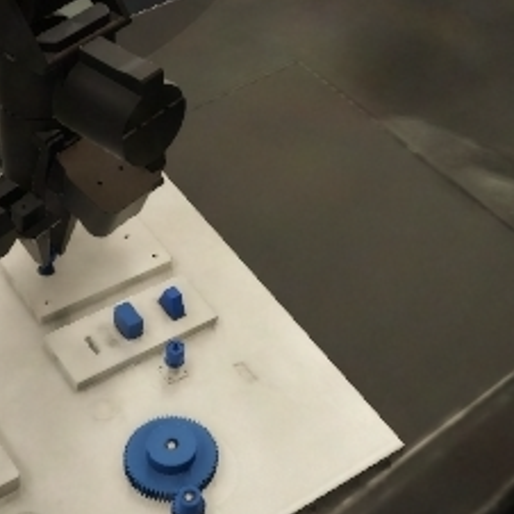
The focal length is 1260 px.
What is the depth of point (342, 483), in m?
0.851
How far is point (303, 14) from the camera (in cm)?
127.2
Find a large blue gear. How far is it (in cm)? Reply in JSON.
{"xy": [201, 451], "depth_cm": 84.1}
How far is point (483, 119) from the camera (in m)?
1.186
